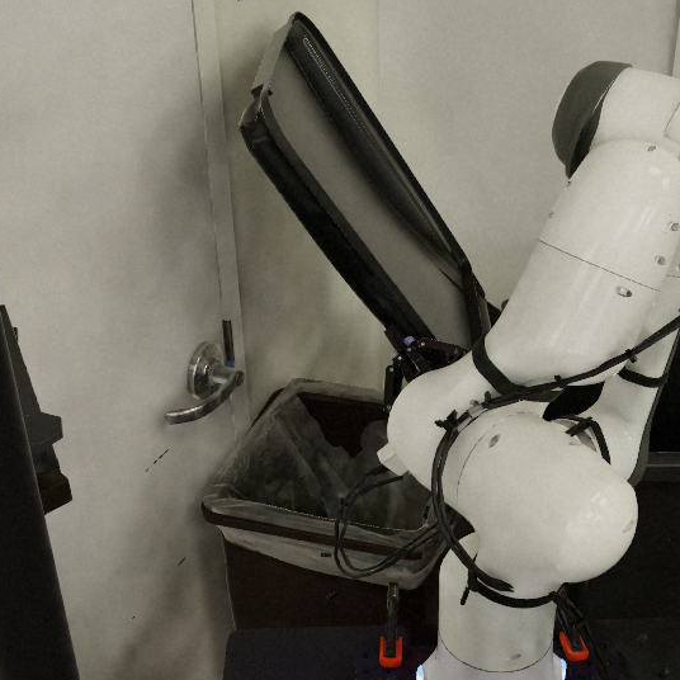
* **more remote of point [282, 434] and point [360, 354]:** Point [360, 354]
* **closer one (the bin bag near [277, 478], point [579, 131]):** Point [579, 131]
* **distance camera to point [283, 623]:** 1.7 meters
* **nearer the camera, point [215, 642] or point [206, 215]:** Point [206, 215]
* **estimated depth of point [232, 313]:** 1.7 meters
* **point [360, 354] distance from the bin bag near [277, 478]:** 0.5 meters
